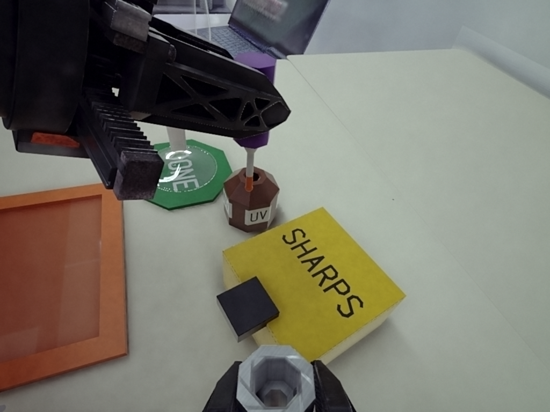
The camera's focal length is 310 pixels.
In this image, the depth of the bin at (x=310, y=294) is roughly 7 inches.
In this image, the depth of the glue bottle at (x=265, y=185) is roughly 10 inches.
In this image, the depth of the point at (x=280, y=17) is roughly 34 inches.
